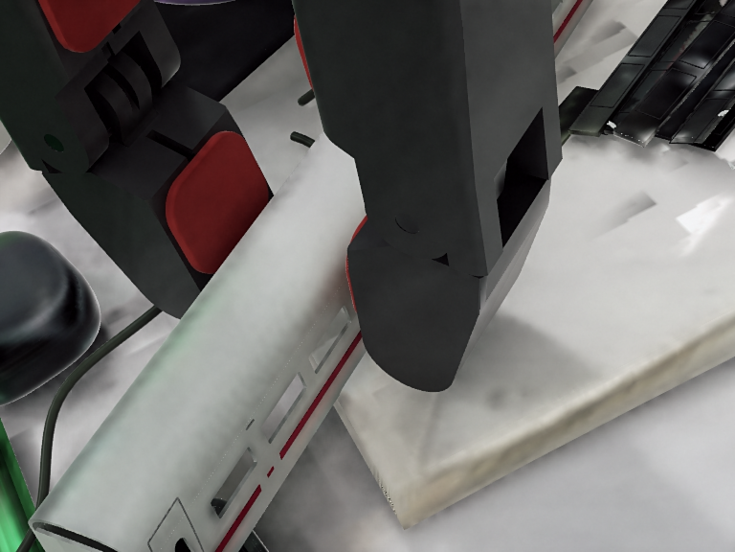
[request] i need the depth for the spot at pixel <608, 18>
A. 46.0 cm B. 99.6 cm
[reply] A
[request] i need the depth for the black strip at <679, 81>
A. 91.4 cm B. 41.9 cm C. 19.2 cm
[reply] B
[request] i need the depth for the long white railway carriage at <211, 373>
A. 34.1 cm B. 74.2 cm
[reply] A
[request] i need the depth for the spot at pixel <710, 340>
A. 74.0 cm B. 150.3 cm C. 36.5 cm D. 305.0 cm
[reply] C
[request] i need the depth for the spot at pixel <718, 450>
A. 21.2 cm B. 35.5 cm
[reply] B
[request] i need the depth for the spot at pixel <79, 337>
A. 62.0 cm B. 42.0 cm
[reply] B
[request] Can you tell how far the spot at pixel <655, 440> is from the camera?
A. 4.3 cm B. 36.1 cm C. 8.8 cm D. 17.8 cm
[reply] B
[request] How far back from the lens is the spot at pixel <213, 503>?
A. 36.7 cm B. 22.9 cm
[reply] A
